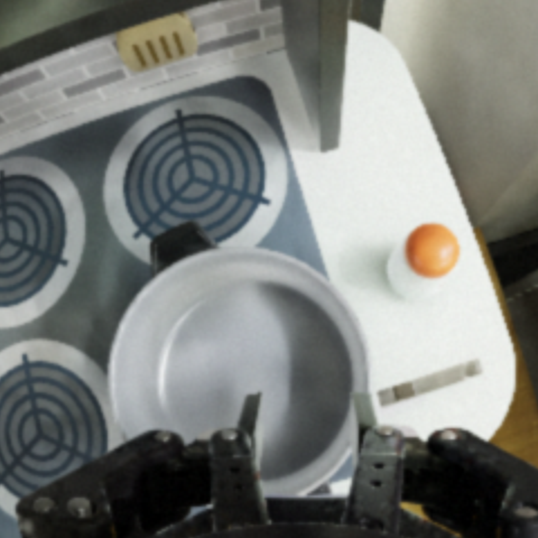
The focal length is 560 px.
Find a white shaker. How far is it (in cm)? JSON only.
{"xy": [424, 263], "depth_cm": 26.4}
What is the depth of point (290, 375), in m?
0.30
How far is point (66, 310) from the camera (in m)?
0.32
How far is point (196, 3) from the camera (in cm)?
14.1
